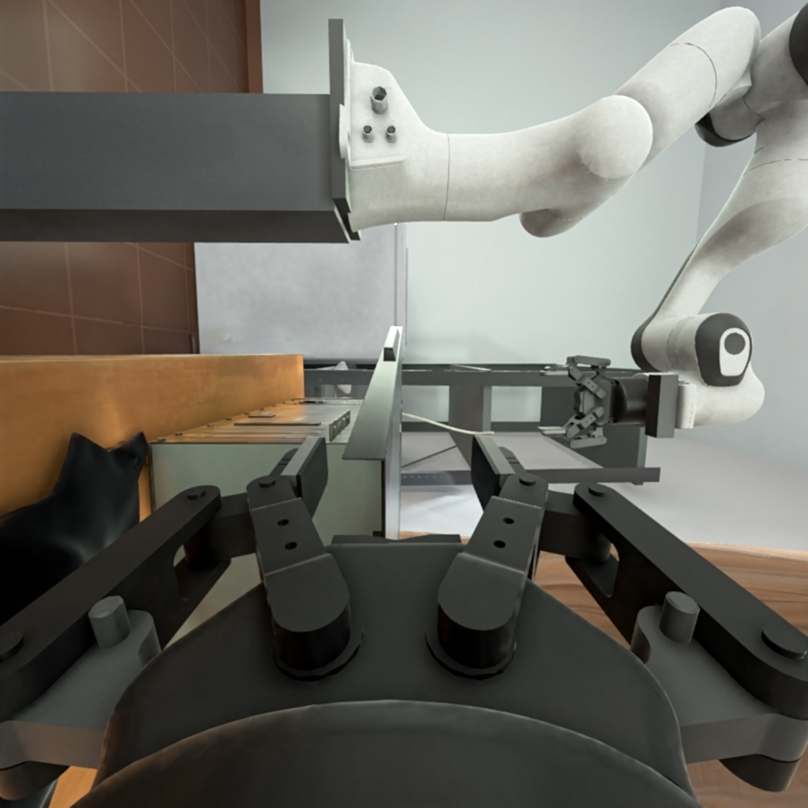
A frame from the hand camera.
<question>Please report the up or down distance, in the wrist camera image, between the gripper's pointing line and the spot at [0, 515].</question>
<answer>Down 3.2 cm</answer>
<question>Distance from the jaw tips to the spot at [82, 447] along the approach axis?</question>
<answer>Approximately 4.6 cm</answer>
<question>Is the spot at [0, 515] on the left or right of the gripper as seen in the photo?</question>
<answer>Left</answer>
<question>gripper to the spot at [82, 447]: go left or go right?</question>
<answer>Left</answer>
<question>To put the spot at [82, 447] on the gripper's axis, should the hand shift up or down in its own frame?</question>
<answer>Down</answer>
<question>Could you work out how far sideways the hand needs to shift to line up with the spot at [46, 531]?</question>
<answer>Left 17.0 cm</answer>
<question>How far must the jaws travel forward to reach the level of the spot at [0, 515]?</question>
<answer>Approximately 0.7 cm</answer>
